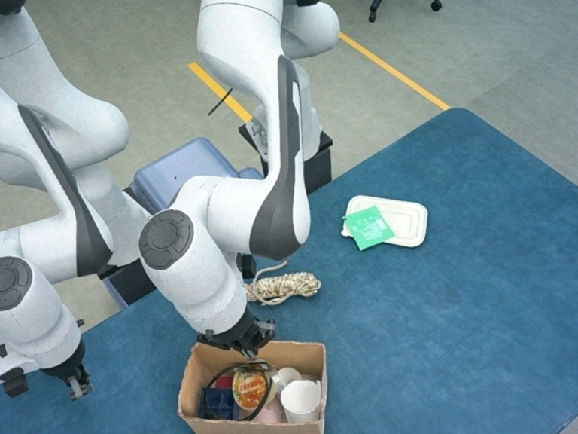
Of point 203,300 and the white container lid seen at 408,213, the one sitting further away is the white container lid seen at 408,213.
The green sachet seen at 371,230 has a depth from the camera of 1200 millimetres.
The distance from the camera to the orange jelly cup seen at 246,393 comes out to 940 millimetres.
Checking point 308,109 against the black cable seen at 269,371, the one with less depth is the black cable seen at 269,371.
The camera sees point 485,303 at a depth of 1084 millimetres.
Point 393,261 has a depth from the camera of 1163 millimetres.
